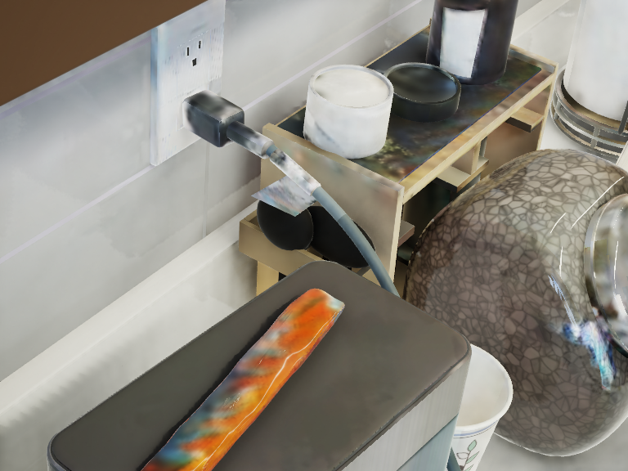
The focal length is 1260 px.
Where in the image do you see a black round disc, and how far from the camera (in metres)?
(432, 89), 1.014 metres

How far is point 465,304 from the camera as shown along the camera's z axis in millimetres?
955

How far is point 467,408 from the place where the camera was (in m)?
0.939

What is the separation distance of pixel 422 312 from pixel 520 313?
0.163 meters

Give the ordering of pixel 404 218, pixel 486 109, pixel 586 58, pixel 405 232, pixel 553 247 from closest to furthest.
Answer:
pixel 553 247 → pixel 405 232 → pixel 486 109 → pixel 404 218 → pixel 586 58

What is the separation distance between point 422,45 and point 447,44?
64 mm

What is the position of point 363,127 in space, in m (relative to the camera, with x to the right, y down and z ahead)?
(0.037, -0.080, 0.933)

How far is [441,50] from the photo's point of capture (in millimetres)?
1046

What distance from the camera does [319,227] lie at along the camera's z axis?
0.950m

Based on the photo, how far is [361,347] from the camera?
2.470ft

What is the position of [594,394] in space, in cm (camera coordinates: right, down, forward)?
(20.5, 11.6, 91.9)

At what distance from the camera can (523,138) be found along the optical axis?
113.8cm

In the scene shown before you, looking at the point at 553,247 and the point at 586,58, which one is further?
the point at 586,58

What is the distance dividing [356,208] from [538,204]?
0.135 meters

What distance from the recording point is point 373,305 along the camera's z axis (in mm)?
784

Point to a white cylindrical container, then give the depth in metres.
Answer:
(335, 121), 0.931 metres

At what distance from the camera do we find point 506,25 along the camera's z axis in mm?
1030

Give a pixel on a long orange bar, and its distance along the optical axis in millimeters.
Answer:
(197, 446), 665 millimeters

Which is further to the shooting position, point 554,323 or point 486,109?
point 486,109

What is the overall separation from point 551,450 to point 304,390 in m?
0.327
